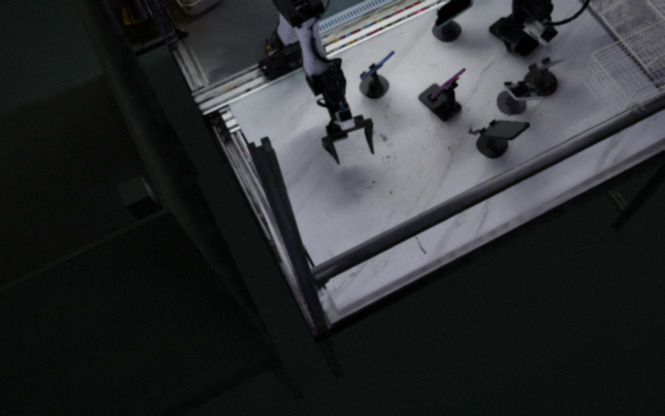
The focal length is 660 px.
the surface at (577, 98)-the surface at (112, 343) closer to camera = surface at (112, 343)
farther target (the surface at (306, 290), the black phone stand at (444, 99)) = black phone stand at (444, 99)
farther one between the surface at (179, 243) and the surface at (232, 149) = surface at (232, 149)
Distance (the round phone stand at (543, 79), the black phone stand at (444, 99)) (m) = 0.3
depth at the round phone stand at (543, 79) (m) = 1.9
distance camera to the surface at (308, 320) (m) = 1.7
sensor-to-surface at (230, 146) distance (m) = 2.0
